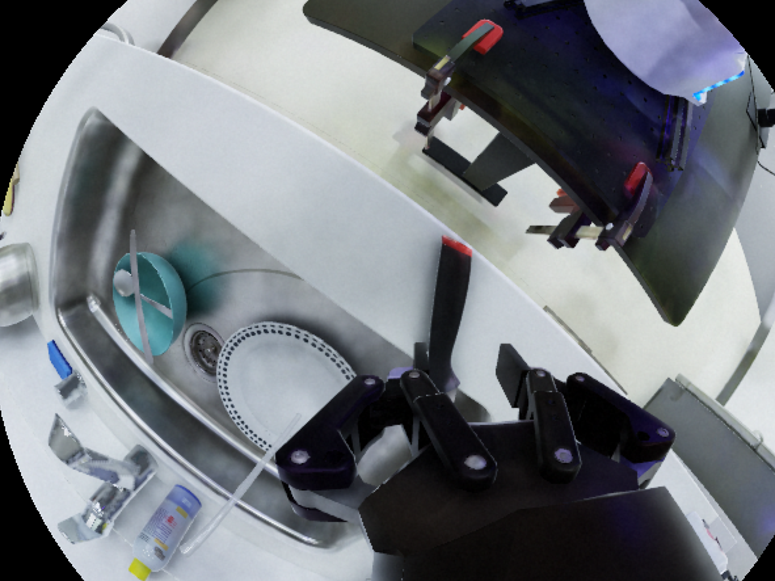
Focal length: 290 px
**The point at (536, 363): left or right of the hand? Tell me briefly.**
The point at (536, 363) lies to the gripper's right.

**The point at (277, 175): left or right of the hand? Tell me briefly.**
The point at (277, 175) lies to the gripper's left.

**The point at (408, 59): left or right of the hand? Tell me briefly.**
The point at (408, 59) lies to the gripper's left.

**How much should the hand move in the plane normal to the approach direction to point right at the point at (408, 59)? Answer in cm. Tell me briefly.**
Move 3.4 centimetres to the left and 23.9 centimetres up.

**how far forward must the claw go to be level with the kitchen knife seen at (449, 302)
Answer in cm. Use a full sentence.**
The forward offset of the kitchen knife seen at (449, 302) from the gripper's fingertips along the gripper's axis is 4.9 centimetres.

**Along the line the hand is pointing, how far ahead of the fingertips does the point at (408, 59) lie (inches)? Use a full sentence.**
The forward offset of the point at (408, 59) from the gripper's fingertips along the gripper's axis is 4.2 inches.

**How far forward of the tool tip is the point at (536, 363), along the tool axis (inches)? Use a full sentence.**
Measured along the approach axis, the fingertips are short of the point at (536, 363) by 2.5 inches.

